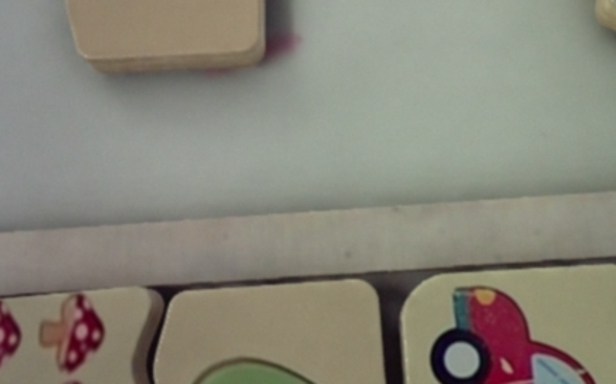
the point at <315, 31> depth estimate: 4.0 inches
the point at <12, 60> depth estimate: 4.1 inches
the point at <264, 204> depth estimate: 3.8 inches
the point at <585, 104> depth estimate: 3.8 inches
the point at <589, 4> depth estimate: 3.9 inches
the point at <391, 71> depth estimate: 3.9 inches
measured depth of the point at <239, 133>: 3.9 inches
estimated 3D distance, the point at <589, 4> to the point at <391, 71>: 1.2 inches
